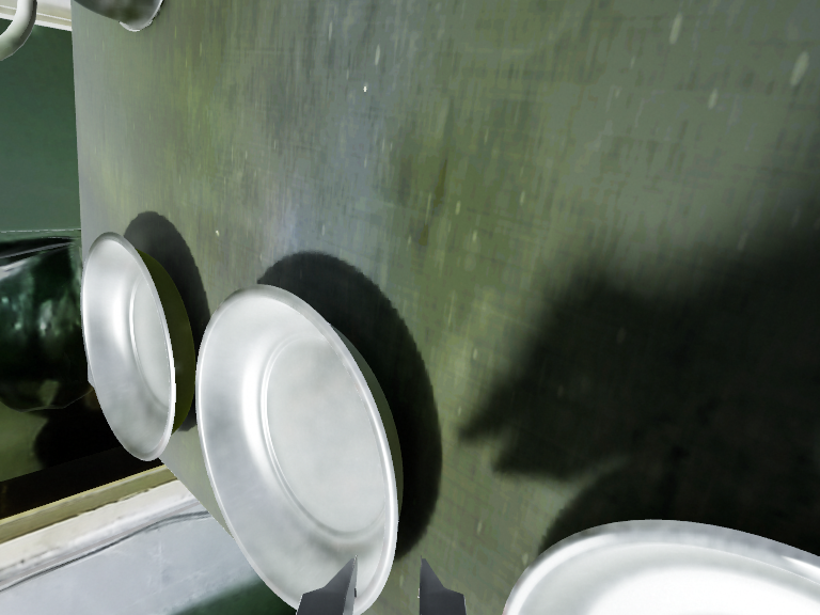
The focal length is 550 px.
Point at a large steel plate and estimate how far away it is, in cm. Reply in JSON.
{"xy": [287, 511], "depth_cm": 32.2}
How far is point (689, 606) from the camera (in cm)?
17.2
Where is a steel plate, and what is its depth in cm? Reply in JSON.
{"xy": [133, 381], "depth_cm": 45.8}
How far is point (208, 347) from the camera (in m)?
0.31
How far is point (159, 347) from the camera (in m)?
0.42
